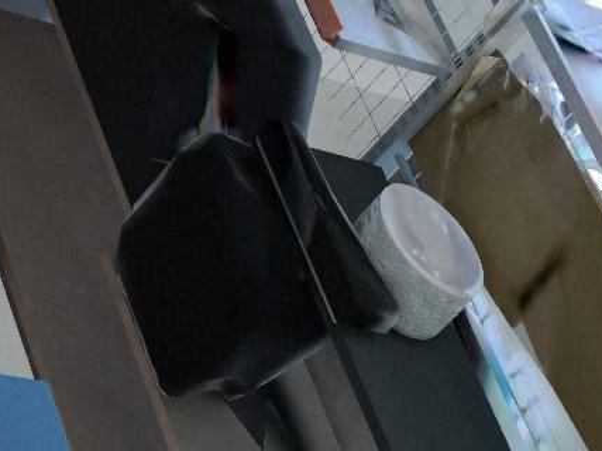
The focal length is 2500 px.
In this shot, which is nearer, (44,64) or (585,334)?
(585,334)

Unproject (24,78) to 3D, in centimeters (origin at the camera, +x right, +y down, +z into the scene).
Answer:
(-58.2, -31.0, 526.1)

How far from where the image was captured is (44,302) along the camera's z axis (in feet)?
15.723

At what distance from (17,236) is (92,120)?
0.295 meters

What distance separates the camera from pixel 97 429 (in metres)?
4.638

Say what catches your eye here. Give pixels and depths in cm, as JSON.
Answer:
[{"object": "black bag", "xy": [212, 234], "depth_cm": 432.1}, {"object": "black slab", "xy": [337, 238], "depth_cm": 430.0}, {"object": "squat cylinder", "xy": [422, 252], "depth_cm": 435.4}]

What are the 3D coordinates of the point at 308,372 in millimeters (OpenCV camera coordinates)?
(13, 280, 4759)

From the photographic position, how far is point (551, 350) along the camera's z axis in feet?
14.135

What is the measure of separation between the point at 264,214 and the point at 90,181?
882 mm

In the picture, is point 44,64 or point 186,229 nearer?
point 186,229

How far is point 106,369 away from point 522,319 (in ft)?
2.835

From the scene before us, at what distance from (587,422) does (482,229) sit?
449 mm

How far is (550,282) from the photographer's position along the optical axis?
14.237ft

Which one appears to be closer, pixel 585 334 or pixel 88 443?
pixel 585 334

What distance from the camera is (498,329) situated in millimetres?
4441

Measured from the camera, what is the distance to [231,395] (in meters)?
4.500

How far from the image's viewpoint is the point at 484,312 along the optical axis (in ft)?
14.680

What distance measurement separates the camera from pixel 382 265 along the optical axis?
169.31 inches
